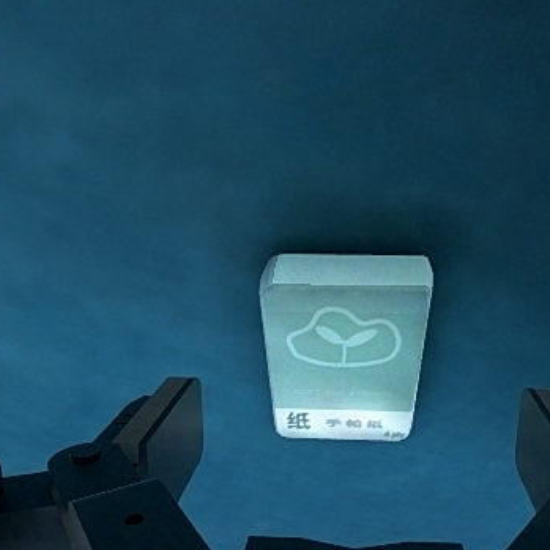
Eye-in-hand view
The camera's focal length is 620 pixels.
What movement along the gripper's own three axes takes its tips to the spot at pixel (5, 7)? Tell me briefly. 9.2cm left, 9.9cm up and 3.2cm forward to get there.
